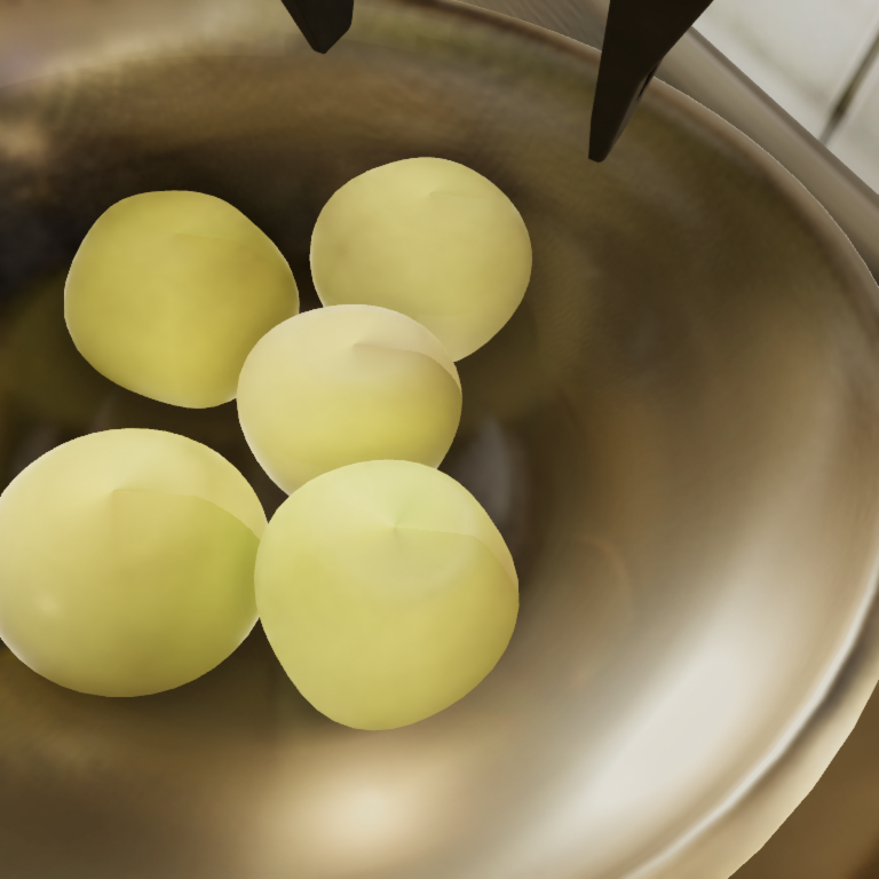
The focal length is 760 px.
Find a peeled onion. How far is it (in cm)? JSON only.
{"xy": [379, 606], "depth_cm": 13.6}
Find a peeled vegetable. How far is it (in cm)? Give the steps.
Pixel: (400, 215)
Edges: (324, 206), (525, 292)
Span in the image = √((525 − 324)² + (292 − 206)²) = 219 px
Actual span ≈ 6.2 cm
Depth = focal length × actual span / span in the image = 760 × 6.2 / 219 = 21.5 cm
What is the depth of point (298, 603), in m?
0.140
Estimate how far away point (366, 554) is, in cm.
14.2
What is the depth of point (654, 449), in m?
0.211
